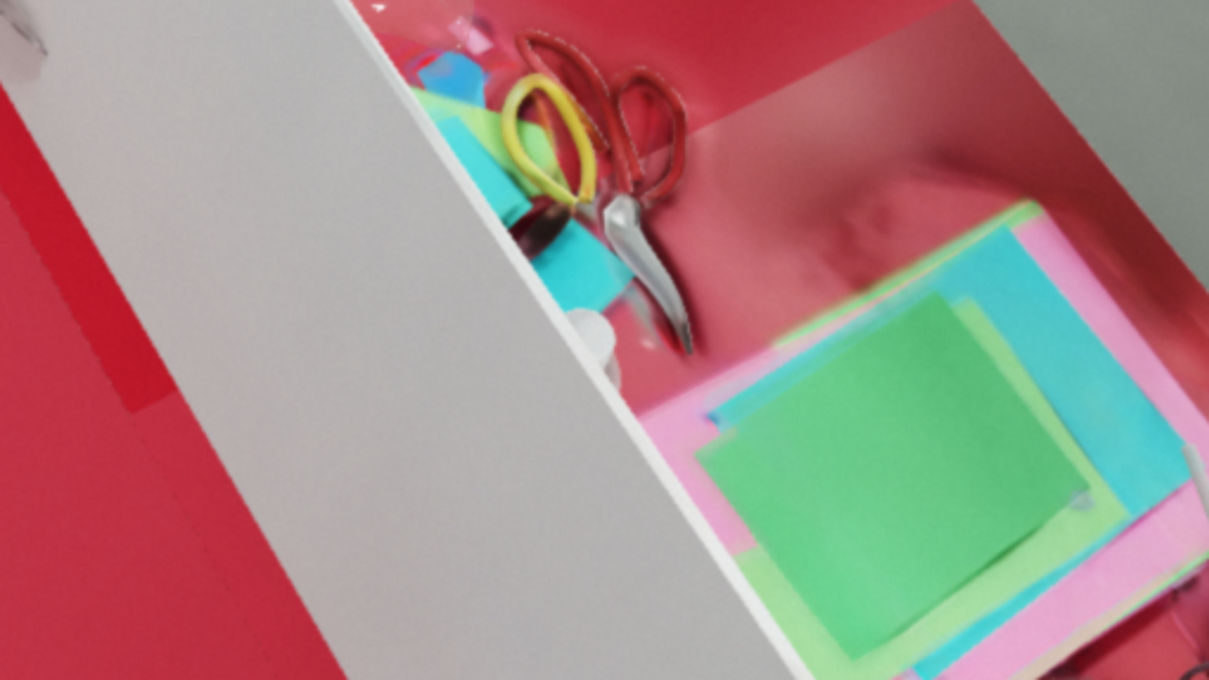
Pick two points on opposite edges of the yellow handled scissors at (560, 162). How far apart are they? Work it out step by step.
True span ≈ 5.1 cm
Opposite edges: (519, 168), (594, 158)
Span in the image = √((594 - 519)² + (168 - 158)²) = 76 px
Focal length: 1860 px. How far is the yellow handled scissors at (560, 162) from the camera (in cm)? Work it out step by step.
Depth = focal length · true span / span in the image = 1860 · 5.1 / 76 = 124.8 cm
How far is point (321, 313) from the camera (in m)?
0.912
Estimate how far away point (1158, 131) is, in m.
2.263
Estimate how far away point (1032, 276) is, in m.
1.252
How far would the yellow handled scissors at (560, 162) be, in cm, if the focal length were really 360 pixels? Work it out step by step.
Depth = focal length · true span / span in the image = 360 · 5.1 / 76 = 24.2 cm
